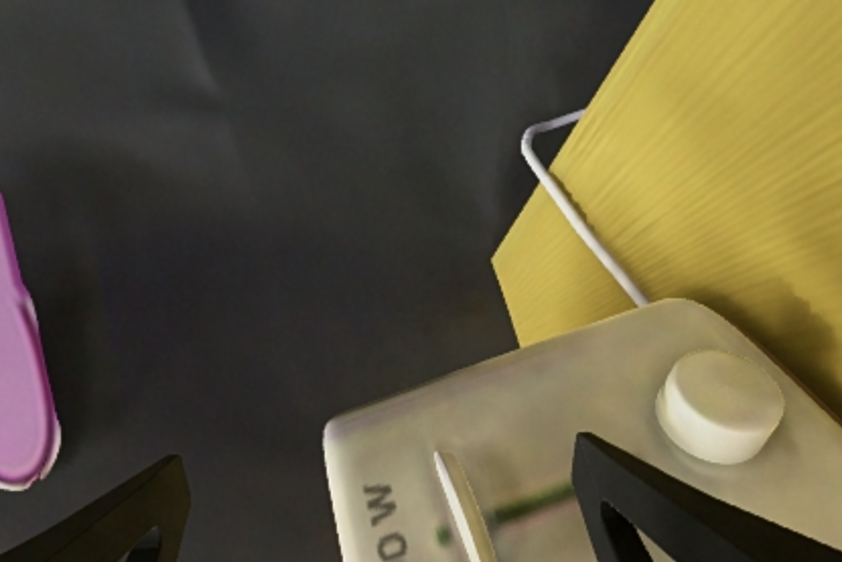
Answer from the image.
<question>My fingers vs the white toaster cord: how far apart, left to right?</question>
<answer>right: 11.1 centimetres</answer>
<question>how far do my fingers have to go to hit the surface at (418, 506), each way</question>
<answer>right: 1.1 centimetres / down: 3.7 centimetres / forward: 2.2 centimetres</answer>
<question>In the gripper's own frame, what's the up/down move from the current aim to the white toaster cord?</question>
<answer>up: 1.2 centimetres</answer>
<question>Could you tell me how far to the left or right the surface at (790, 504) is from the fingers?</question>
<answer>right: 11.1 centimetres</answer>
<question>pointing line of jaws within 2 centimetres of the surface at (512, 416)
True or false?</question>
<answer>false</answer>
